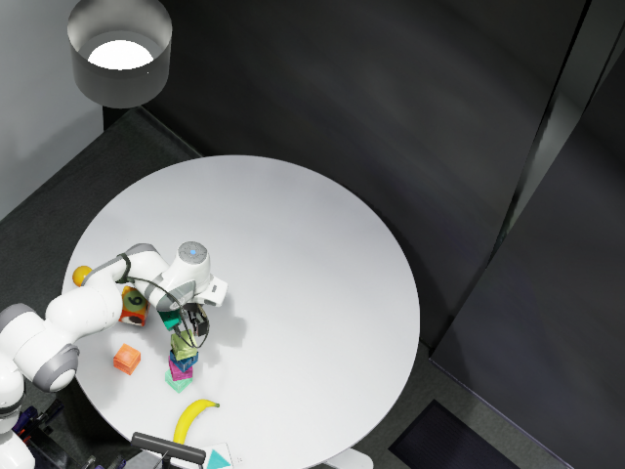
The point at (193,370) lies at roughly 3.9 metres from the camera.
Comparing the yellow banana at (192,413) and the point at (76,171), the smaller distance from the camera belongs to the yellow banana at (192,413).
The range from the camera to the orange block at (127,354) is 3.9 metres.
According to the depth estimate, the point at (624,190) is 3.5 metres from the camera.
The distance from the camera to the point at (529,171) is 3.9 metres.
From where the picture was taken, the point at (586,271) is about 3.9 metres away.
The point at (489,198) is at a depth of 4.0 metres.
